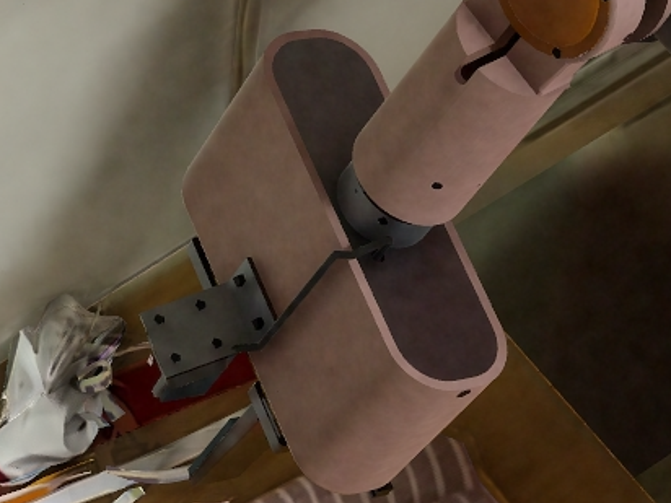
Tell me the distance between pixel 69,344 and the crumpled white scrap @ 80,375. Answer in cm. The distance separating pixel 69,344 and the crumpled white scrap @ 80,375 is roughly 2.2 centimetres.
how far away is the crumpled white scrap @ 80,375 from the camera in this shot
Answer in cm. The estimated depth of the crumpled white scrap @ 80,375 from the camera is 112.2 centimetres.
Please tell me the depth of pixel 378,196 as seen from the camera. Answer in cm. In this image, the depth of pixel 378,196 is roughly 95.4 centimetres.
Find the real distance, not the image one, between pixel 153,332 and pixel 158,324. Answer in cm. As the crow flies, pixel 153,332 to pixel 158,324 is 0.3 centimetres.
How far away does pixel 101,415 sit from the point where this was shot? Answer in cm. Pixel 101,415 is at a depth of 114.5 centimetres.
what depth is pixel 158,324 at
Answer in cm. In camera coordinates, pixel 158,324 has a depth of 101.9 centimetres.
